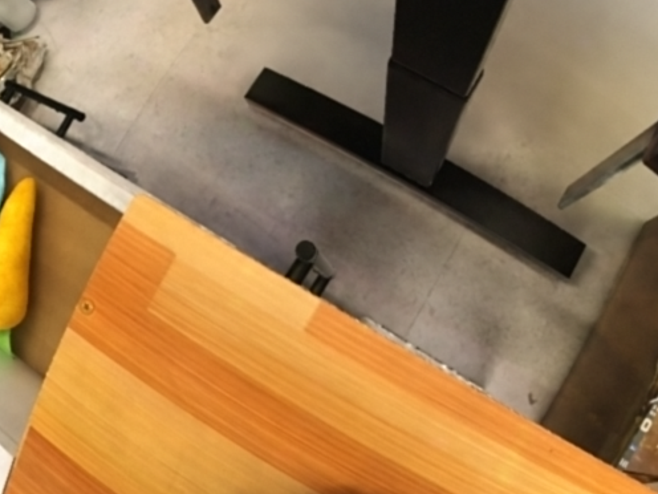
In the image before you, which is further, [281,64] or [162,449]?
[281,64]

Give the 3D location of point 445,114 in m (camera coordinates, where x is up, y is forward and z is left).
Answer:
(0.136, 0.490, -0.116)

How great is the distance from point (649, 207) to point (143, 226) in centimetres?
84.9

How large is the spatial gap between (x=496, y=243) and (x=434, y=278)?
11.8 centimetres

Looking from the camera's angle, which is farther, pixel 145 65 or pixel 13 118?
pixel 145 65

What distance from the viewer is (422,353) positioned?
0.317 m

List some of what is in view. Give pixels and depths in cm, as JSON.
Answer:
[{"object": "carrot toy", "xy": [13, 251], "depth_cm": 30.1}]

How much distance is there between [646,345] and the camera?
0.478m

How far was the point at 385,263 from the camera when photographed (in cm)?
78.9

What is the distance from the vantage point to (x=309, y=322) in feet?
0.712

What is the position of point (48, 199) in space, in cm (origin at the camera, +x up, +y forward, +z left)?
(3.8, 32.6, 20.4)

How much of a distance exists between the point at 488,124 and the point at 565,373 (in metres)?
0.439

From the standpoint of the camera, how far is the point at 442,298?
775mm

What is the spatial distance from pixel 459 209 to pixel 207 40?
1.814 feet

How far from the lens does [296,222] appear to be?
0.810 metres

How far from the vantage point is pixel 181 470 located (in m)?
0.213

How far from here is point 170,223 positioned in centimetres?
22.9

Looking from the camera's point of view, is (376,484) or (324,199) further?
(324,199)
